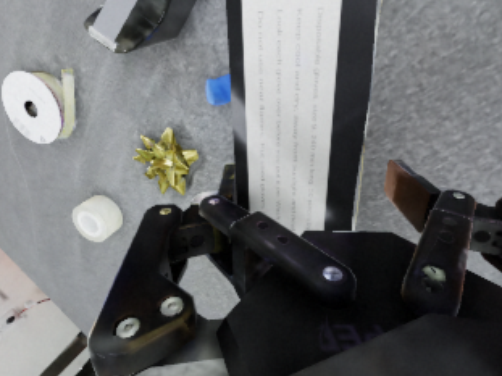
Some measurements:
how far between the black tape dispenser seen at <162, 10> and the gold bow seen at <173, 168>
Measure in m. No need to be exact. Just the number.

0.15

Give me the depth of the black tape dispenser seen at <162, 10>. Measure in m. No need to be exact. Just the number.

0.21

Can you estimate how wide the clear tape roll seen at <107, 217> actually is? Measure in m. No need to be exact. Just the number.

0.06

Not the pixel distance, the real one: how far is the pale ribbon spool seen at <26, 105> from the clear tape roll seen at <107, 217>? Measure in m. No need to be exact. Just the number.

0.16

